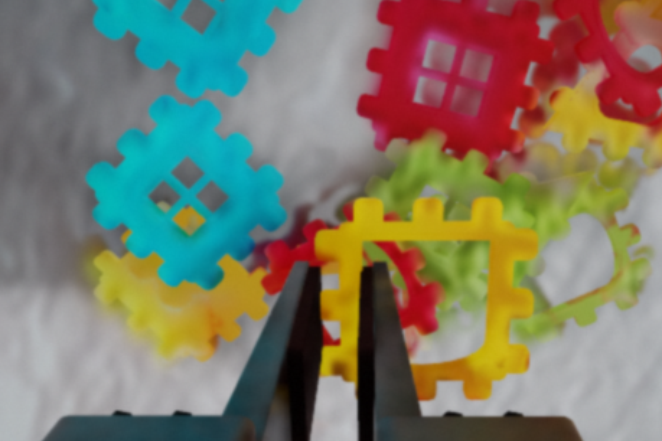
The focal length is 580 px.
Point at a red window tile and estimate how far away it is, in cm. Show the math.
Pixel: (398, 91)
Edge pixels: (368, 54), (539, 92)
Span in the image = √((539 − 368)² + (92 − 54)²) = 175 px
Real span ≈ 5.5 cm
Depth = focal length × real span ÷ span in the image = 580 × 5.5 ÷ 175 = 18.2 cm
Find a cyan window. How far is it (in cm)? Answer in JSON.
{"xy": [224, 49], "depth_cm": 17.7}
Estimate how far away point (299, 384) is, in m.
0.11
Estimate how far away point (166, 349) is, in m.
0.22
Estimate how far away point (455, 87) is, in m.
0.18
